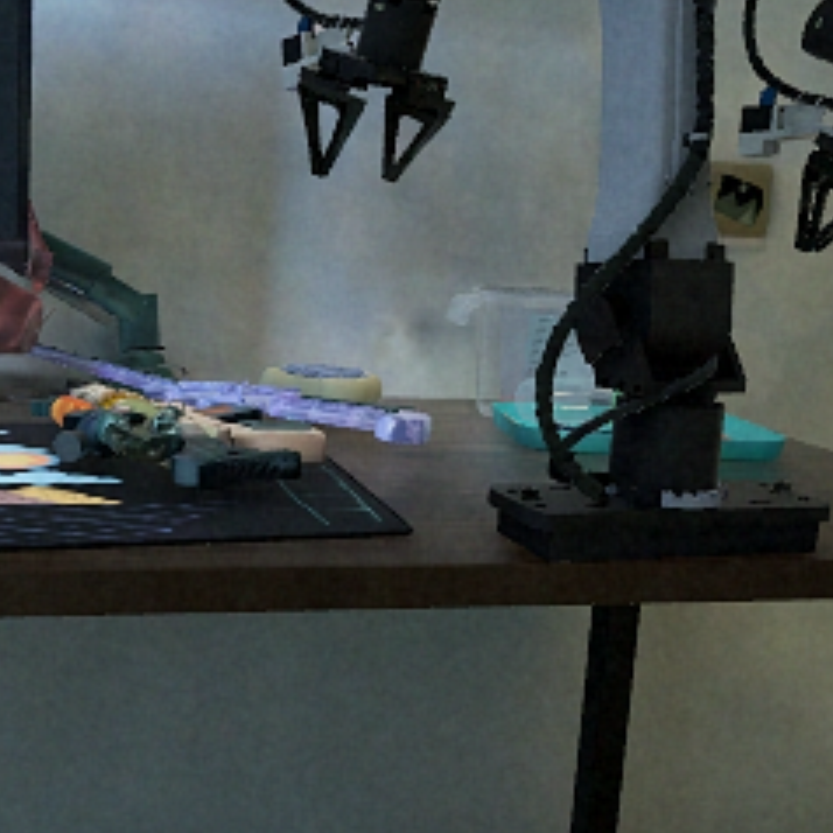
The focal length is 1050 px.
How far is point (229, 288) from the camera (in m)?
1.168
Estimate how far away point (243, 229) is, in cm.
116.1
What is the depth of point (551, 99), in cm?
120.8
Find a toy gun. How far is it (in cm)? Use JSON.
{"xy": [222, 442], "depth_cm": 72.4}
